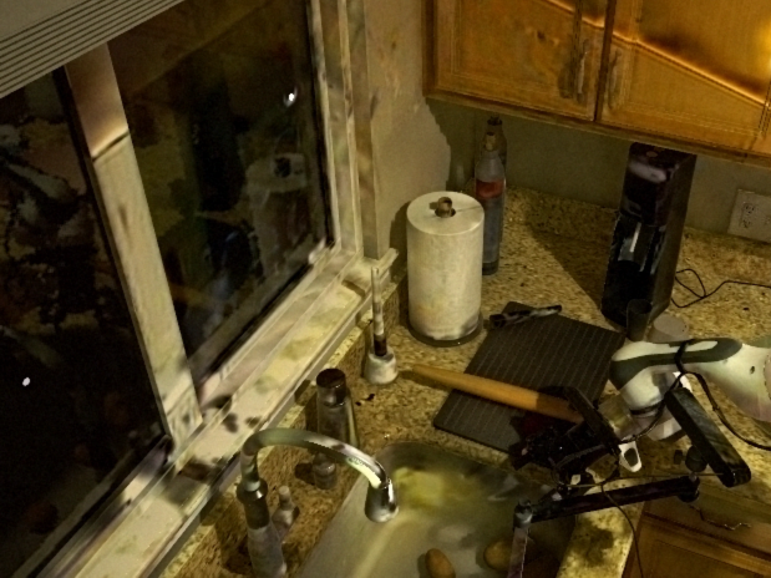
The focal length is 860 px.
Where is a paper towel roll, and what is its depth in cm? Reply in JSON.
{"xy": [457, 300], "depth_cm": 181.9}
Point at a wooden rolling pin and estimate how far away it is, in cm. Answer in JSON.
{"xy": [470, 385], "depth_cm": 173.2}
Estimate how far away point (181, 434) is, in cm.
135.0
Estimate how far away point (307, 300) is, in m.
1.644
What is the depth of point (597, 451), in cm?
153.6
